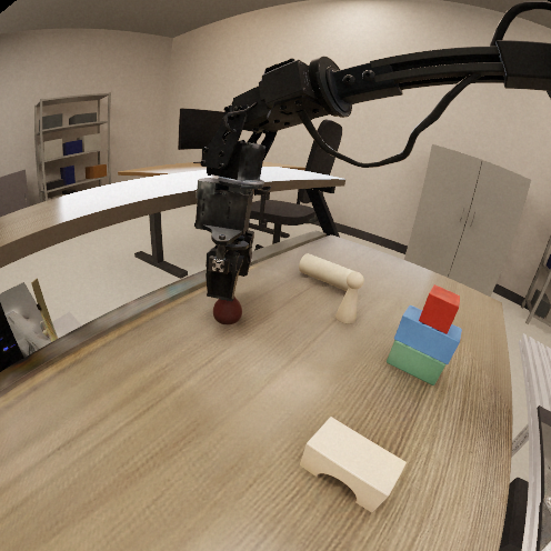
(1) Report the depth value at the red cube at [446, 304]. Measure in centimetres. Just the number.
Solution: 22.3
(2) How far is the green block at [416, 367] from the natural wood cylinder at [313, 268], in centimetres? Just the number.
Solution: 21.2
(3) Does the gap between the lens and the green block at [416, 367] exceed 40 centimeters?
Solution: no
